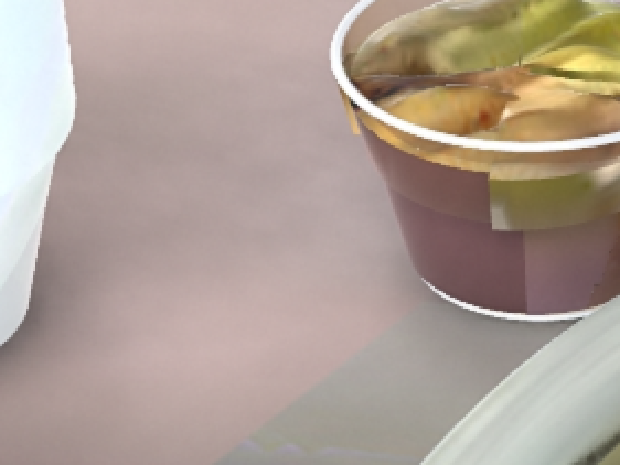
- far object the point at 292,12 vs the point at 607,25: the point at 292,12
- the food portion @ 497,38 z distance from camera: 40.8 inches
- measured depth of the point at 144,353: 40.1 inches
